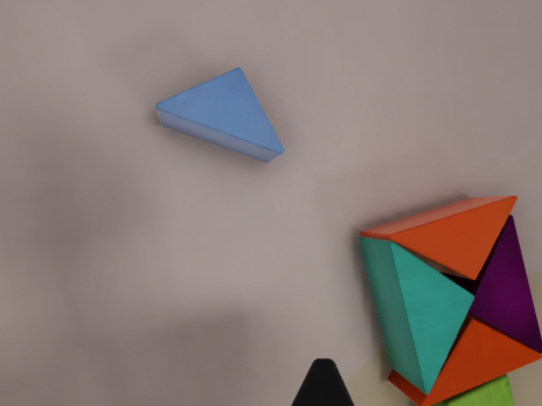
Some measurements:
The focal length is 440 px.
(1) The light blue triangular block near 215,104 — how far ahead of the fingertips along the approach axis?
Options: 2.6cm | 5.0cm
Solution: 5.0cm
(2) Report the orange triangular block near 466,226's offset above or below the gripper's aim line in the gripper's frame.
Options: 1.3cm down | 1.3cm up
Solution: 1.3cm up
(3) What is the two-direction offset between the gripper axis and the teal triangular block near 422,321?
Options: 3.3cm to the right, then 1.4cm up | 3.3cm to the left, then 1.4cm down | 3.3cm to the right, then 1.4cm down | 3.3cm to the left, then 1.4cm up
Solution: 3.3cm to the right, then 1.4cm down
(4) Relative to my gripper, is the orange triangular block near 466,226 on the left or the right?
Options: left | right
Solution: right
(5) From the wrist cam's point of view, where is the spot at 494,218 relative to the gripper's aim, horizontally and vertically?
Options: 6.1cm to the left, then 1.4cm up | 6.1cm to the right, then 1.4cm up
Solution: 6.1cm to the right, then 1.4cm up
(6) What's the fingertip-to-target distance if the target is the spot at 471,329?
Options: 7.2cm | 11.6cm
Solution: 7.2cm
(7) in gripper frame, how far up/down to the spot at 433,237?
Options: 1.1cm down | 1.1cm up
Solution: 1.1cm up
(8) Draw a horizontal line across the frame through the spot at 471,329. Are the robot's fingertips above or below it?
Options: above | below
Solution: below
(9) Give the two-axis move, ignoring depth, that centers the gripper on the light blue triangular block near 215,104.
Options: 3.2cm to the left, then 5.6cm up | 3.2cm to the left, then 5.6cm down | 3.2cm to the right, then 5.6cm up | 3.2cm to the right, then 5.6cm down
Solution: 3.2cm to the left, then 5.6cm up
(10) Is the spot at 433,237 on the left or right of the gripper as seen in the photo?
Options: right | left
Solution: right
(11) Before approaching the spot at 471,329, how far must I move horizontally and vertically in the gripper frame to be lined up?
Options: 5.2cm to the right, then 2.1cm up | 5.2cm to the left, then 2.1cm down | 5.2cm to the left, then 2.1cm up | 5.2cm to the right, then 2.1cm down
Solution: 5.2cm to the right, then 2.1cm down
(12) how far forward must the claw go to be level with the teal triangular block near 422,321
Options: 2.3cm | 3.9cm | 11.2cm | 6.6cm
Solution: 3.9cm
